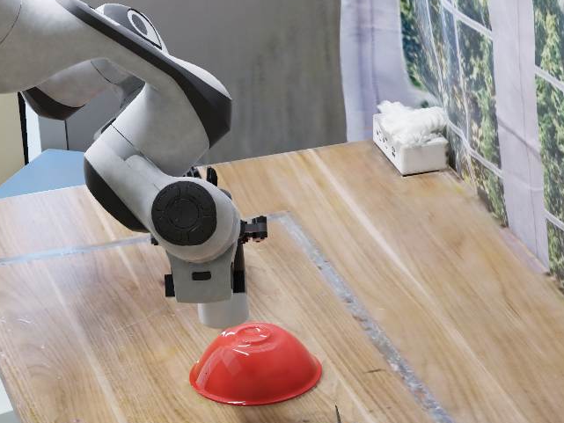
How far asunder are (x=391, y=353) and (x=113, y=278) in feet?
1.468

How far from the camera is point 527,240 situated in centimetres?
348.2

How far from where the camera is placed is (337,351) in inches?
127.51

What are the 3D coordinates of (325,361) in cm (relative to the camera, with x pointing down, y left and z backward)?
(18.7, -5.5, -321.7)

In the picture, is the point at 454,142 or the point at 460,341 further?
the point at 454,142

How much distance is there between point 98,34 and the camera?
267.2 centimetres

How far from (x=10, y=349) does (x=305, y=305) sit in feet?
1.280

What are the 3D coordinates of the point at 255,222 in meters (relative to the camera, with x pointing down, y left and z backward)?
(0.013, 0.030, -2.963)

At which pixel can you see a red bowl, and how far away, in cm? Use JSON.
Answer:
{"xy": [230, 368], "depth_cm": 313.2}

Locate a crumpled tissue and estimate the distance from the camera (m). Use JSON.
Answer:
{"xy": [413, 128], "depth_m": 3.724}

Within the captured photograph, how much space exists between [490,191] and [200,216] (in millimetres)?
956

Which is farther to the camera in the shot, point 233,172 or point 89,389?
point 233,172

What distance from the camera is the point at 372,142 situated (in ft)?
12.623

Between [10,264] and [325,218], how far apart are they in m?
0.448

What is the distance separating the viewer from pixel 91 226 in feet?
11.901

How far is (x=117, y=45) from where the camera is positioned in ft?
8.823

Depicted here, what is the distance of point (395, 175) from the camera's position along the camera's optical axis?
12.244 feet

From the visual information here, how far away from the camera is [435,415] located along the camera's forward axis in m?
3.074

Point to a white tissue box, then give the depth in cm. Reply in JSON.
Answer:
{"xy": [438, 147], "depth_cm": 371.9}

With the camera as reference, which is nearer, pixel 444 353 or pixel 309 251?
pixel 444 353
